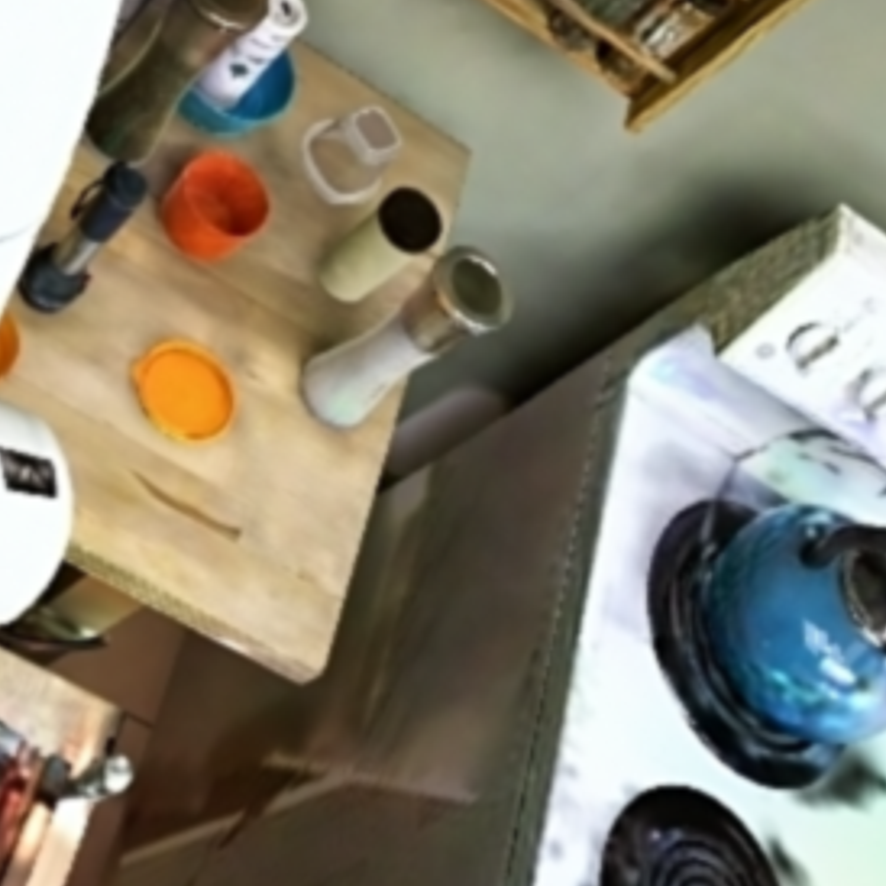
Find the true width of the orange cup at (x=205, y=198). Use feet.
=> 0.3
Check whether the width of the orange lid at (x=176, y=389) is under 0.6 ft.
=> yes
